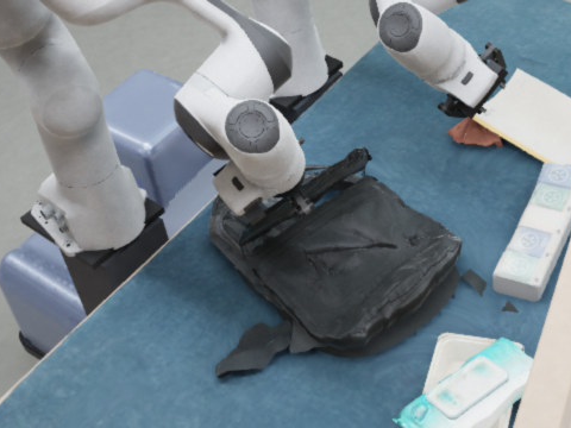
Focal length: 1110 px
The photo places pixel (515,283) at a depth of 1.7 m.
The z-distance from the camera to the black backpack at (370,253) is 1.8 m.
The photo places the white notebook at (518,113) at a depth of 2.0 m.
